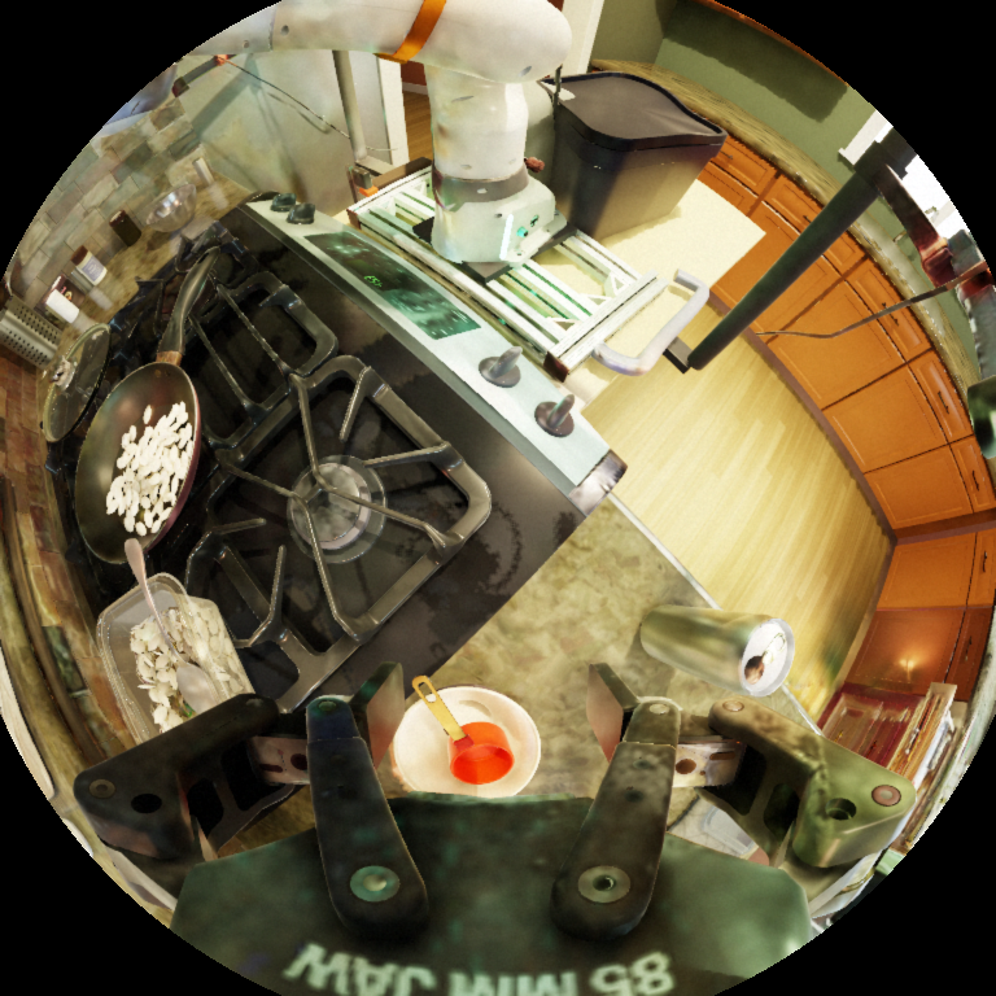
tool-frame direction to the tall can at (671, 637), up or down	down
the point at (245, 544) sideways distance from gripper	25 cm left
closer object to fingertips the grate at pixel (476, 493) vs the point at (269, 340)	the grate at pixel (476, 493)
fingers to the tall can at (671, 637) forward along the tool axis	14 cm
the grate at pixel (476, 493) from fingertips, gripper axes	2 cm left; 9 cm up; 18 cm forward
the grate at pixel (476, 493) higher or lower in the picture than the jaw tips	higher
